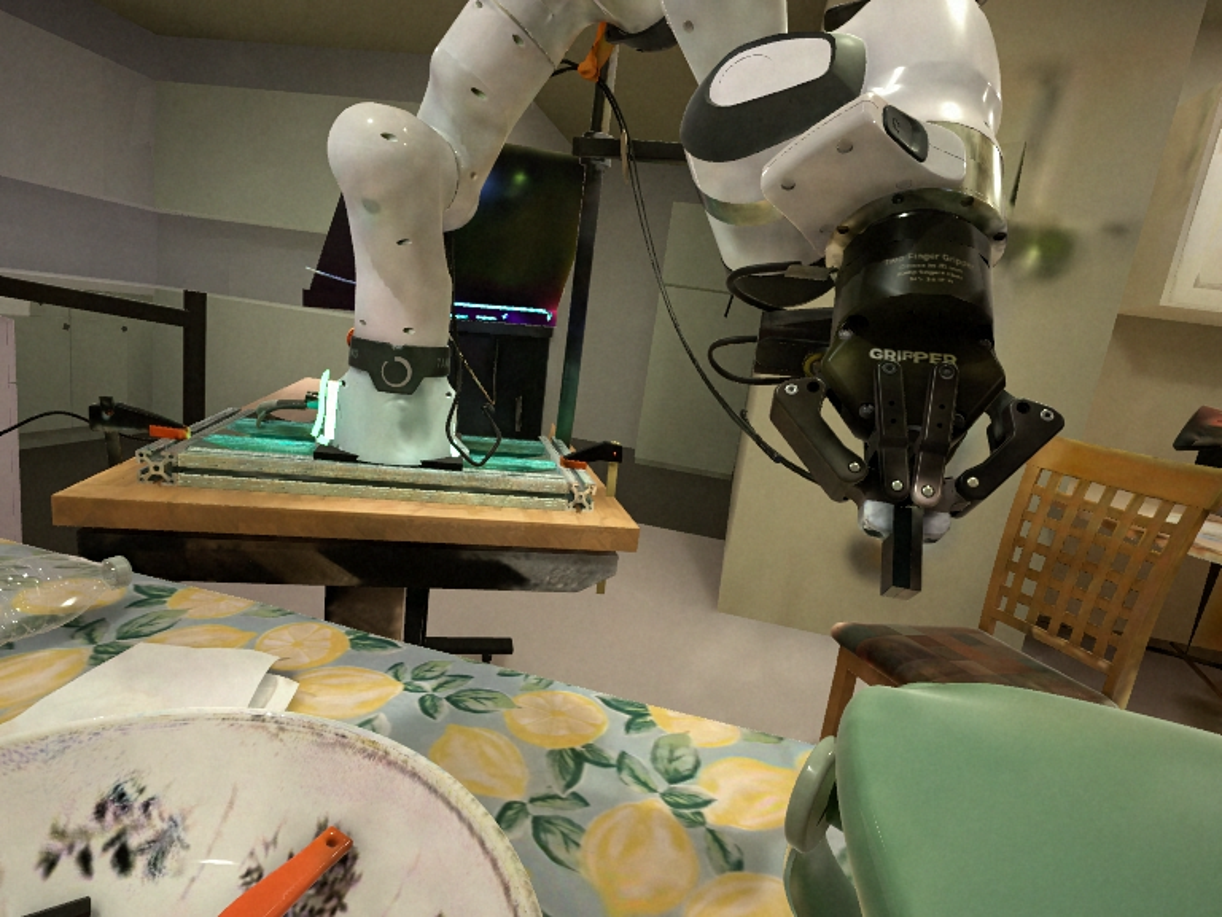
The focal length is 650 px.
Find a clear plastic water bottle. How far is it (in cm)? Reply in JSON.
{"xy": [26, 589], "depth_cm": 48.8}
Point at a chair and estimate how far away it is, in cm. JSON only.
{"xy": [910, 645], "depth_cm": 146.6}
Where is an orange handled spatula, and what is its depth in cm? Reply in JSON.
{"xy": [291, 884], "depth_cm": 28.5}
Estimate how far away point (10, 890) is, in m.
0.288
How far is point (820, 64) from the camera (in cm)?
35.5
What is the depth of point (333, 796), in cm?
33.5
